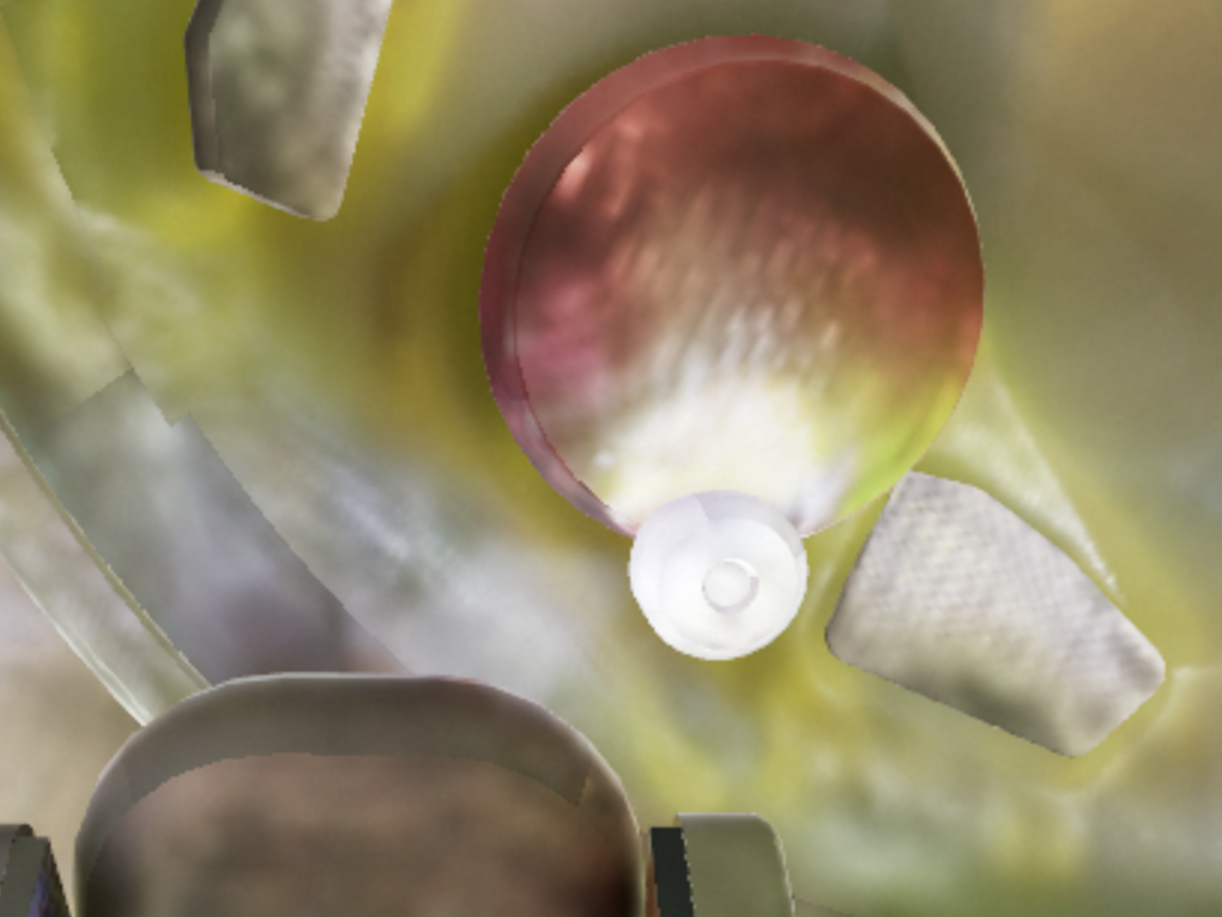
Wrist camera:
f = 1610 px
In the real world, how wide is the red round ball? In centimetres, please.
4.4
Is the small grey tapered block at column 1041, row 652 or is the small remote the farther one from the camera?
small grey tapered block
Edge to edge, how wide is the small grey tapered block at column 1041, row 652? In centimetres, please.
2.0
